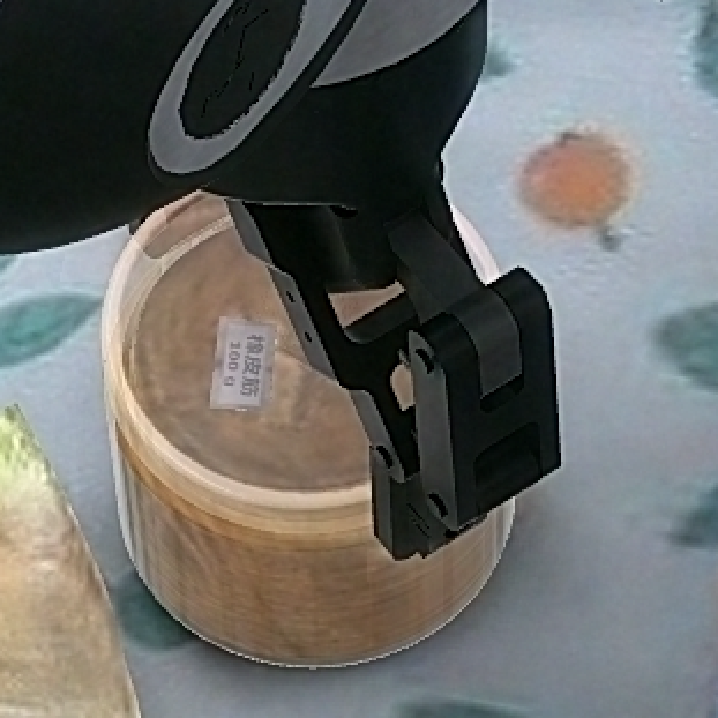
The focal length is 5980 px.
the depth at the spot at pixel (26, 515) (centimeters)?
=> 118.2 centimeters
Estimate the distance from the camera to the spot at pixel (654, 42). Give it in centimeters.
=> 130.8 centimeters
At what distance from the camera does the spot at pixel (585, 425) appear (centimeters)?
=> 126.0 centimeters
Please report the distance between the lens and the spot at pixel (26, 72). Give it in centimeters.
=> 90.0 centimeters
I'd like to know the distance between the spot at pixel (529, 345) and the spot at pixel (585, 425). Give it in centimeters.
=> 16.3 centimeters
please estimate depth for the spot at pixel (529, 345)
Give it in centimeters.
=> 109.9 centimeters
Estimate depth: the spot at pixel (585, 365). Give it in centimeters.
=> 126.8 centimeters
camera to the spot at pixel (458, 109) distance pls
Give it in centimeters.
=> 109.2 centimeters
